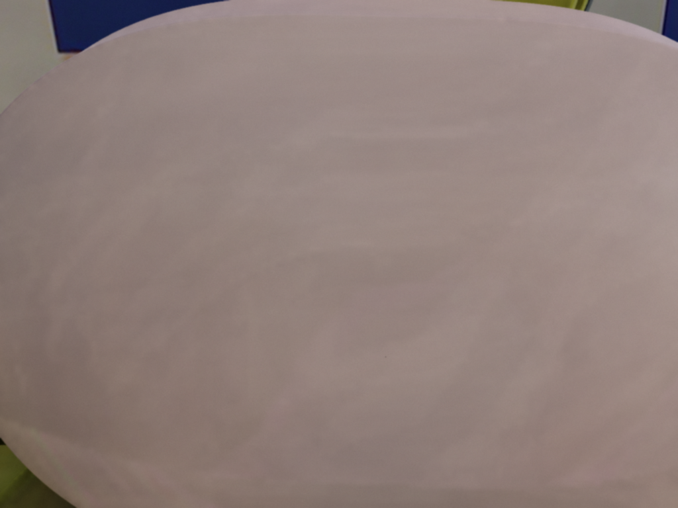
Operator: How far are the surface at (418, 200) and the surface at (220, 491) from each other?
Options: 1.0 inches | 0.4 inches
Robot: 1.0 inches
Operator: What's the range from the camera to the surface at (565, 457)?
Options: 2.1 inches | 4.4 inches
Robot: 2.1 inches
Operator: Is it more than 5 inches from the camera to the surface at (645, 505)?
Options: No | Yes
Robot: No
Operator: Say the depth of the surface at (220, 491).
Options: 1.5 inches | 2.2 inches
Robot: 2.2 inches
Operator: How much distance separates the camera from the surface at (418, 200)?
Options: 3.0 inches | 1.1 inches | 0.7 inches | 1.8 inches
Robot: 1.8 inches
Operator: What depth does the camera see the surface at (183, 398) at?
Options: 1.1 inches | 2.1 inches
Robot: 2.1 inches
Operator: What's the camera depth reading for the surface at (435, 165)?
Options: 1.8 inches | 0.9 inches
Robot: 1.8 inches
